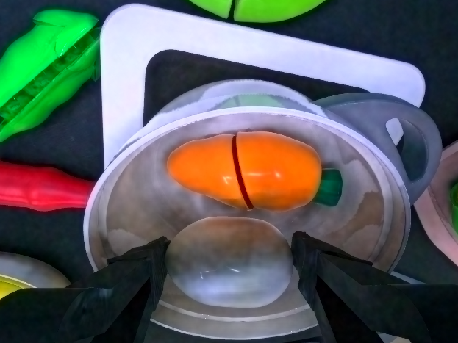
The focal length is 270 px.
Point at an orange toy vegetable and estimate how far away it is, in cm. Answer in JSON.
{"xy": [278, 171], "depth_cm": 10.9}
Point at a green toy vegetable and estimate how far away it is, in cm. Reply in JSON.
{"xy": [5, 77], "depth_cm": 13.3}
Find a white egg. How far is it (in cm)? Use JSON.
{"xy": [235, 261], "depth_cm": 10.5}
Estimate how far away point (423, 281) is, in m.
0.263
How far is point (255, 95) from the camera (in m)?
0.079
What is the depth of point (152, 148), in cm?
14.0
